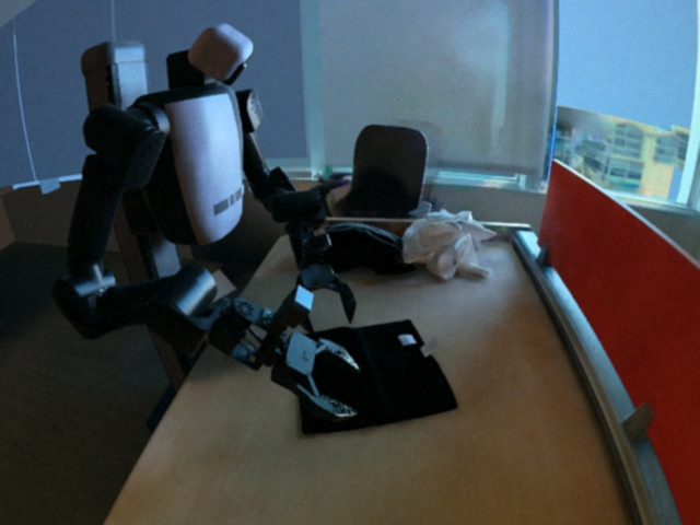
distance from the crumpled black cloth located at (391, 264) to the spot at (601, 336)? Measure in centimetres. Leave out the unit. 65.5
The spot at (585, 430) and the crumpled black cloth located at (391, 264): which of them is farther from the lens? crumpled black cloth located at (391, 264)
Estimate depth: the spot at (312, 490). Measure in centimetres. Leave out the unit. 53.5
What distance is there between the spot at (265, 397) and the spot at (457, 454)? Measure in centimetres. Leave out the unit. 40.9
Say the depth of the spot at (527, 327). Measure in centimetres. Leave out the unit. 89.7
